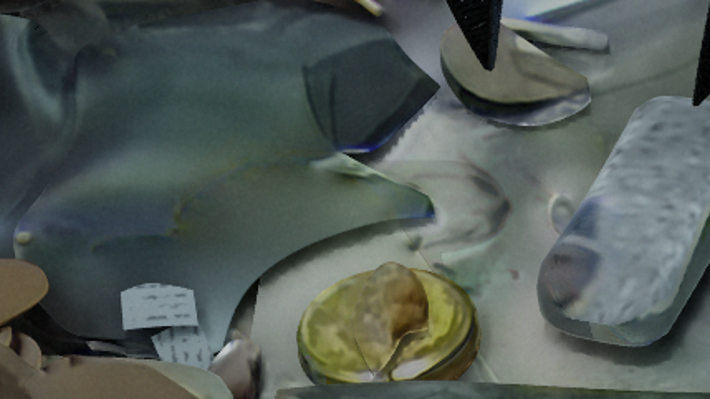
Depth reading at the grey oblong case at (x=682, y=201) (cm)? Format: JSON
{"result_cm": 148}
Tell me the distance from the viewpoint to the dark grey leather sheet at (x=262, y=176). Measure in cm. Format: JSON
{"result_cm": 157}
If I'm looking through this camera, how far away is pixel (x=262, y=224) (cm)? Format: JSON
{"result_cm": 154}
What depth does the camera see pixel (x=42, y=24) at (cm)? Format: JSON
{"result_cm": 173}
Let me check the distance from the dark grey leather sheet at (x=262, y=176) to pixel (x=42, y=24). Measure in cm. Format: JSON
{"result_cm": 22}
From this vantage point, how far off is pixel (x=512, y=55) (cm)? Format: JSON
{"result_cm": 162}
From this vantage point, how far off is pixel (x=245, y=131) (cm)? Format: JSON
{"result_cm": 159}
